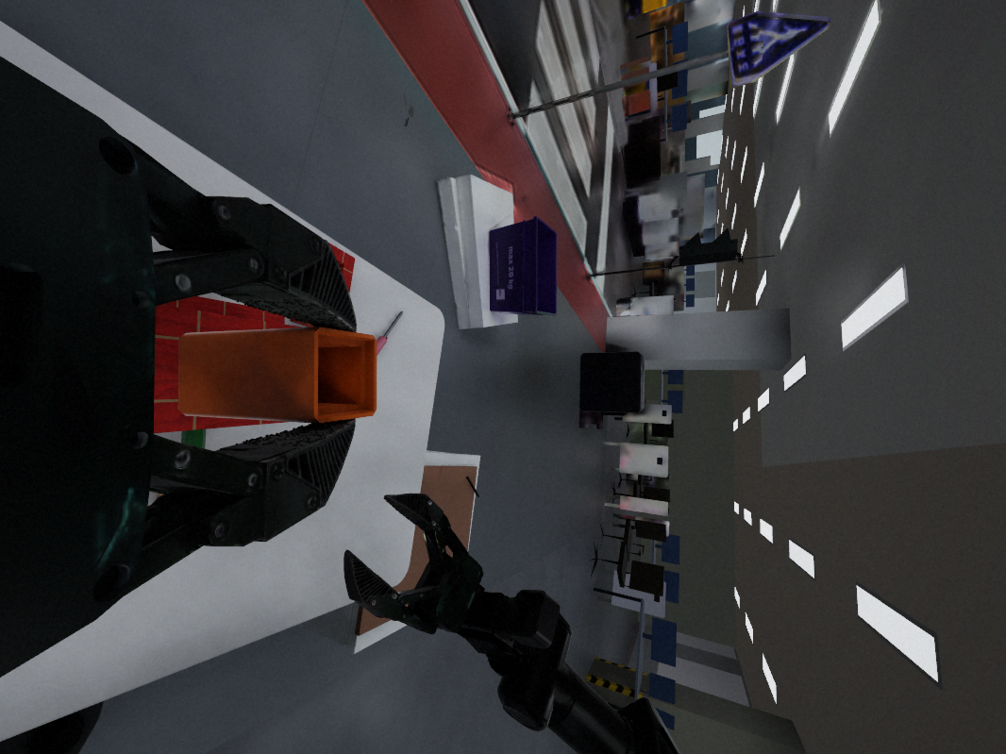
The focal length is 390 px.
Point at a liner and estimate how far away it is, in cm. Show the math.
Position in the image: (276, 373)
Opposite edges: (178, 375), (376, 375)
Size in pixels = 376 - 178 = 198 px
Real size ≈ 9.5 cm
Depth = focal length × real size / size in pixels = 390 × 9.5 / 198 = 18.7 cm
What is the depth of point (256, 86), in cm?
129.0
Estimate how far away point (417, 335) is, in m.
0.83
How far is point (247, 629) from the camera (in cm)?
51.9
